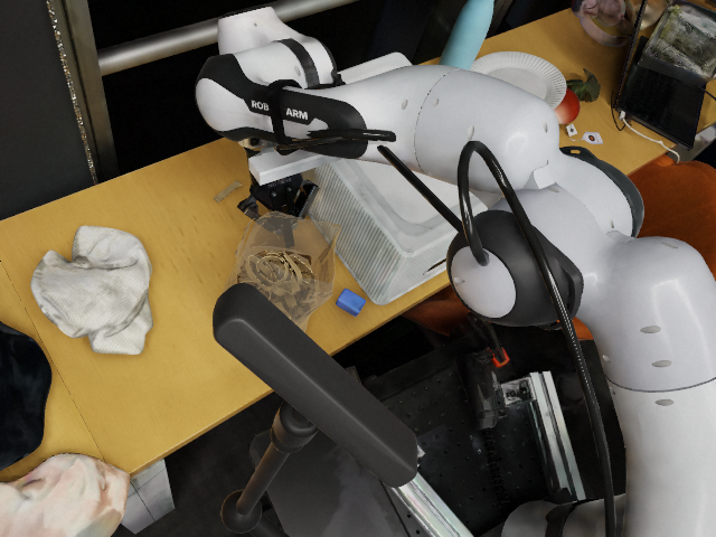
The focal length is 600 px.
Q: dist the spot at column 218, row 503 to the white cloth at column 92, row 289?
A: Estimated: 86.7 cm.
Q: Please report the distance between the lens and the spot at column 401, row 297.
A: It's roughly 106.4 cm from the lens.
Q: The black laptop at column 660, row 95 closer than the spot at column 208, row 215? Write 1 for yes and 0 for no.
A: 0
